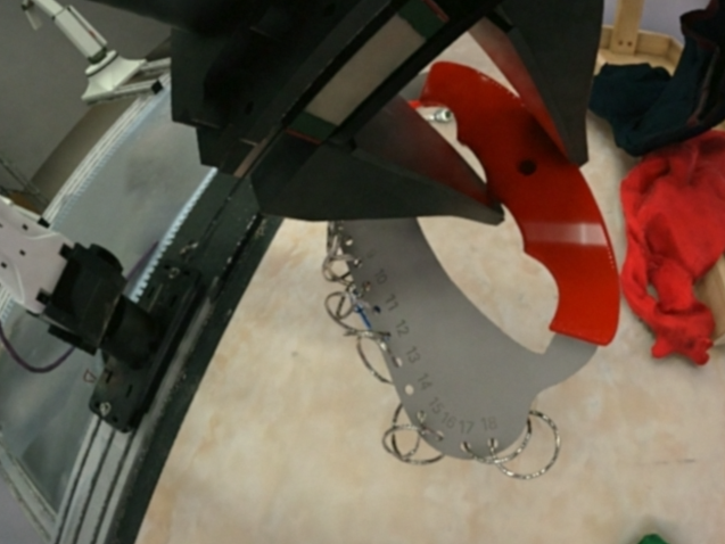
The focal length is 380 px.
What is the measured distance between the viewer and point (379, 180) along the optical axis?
78 millimetres

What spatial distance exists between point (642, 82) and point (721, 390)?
34.0 cm

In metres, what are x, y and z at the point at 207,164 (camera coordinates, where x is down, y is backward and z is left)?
(-0.020, -0.064, 0.029)

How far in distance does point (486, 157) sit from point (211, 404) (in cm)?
33.1

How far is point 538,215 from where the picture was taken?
105mm

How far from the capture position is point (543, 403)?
277mm

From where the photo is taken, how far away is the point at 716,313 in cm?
24.4

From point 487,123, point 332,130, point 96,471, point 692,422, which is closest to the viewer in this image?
point 332,130

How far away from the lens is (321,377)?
0.329 meters

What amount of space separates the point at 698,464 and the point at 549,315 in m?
0.208

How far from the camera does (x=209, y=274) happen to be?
0.418m

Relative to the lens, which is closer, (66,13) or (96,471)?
(96,471)

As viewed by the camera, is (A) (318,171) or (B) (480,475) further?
(B) (480,475)

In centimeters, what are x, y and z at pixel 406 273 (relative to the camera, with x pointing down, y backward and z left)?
(0.1, -13.0, -1.5)

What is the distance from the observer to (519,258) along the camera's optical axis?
351 mm

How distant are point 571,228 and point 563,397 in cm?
23.8

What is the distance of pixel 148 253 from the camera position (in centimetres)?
45.3

